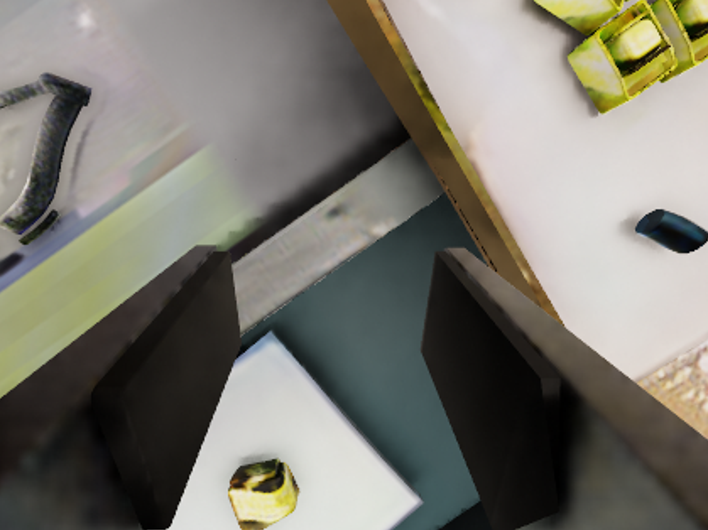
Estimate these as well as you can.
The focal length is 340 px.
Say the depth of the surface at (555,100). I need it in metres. 0.135 m
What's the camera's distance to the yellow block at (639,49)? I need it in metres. 0.119 m
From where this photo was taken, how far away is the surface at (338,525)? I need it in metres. 0.176 m
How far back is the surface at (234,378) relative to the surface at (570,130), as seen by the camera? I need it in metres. 0.036 m
